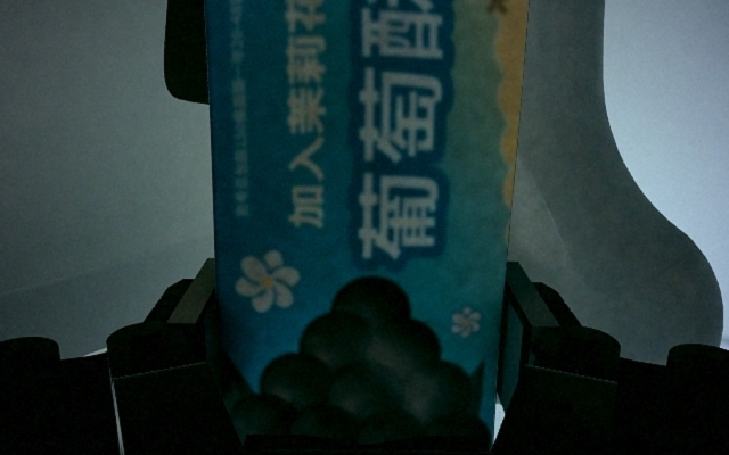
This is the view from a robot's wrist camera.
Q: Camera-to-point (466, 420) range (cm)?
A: 13.4 cm
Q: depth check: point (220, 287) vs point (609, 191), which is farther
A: Point (609, 191)
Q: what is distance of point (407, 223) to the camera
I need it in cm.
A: 12.1 cm
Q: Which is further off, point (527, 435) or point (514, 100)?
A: Point (514, 100)
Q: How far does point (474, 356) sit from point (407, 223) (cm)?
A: 3.0 cm
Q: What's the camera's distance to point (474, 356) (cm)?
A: 13.0 cm
